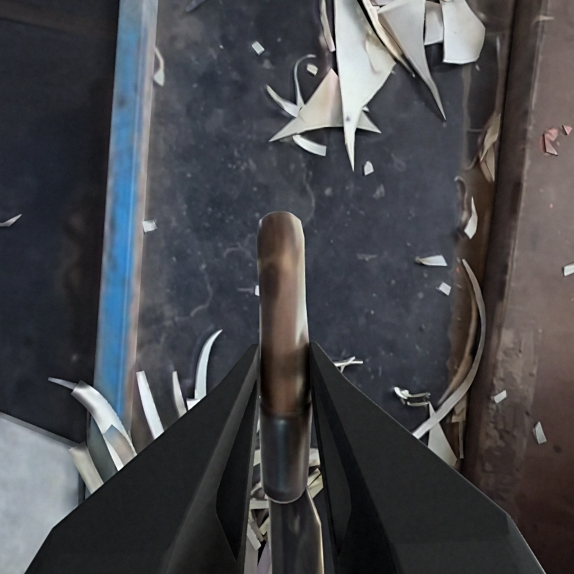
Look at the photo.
Input: Robot hand: nearer to the curved white strip at (98, 410) or to the off-white scrap at (355, 76)? Return JSON.
Output: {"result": "curved white strip"}
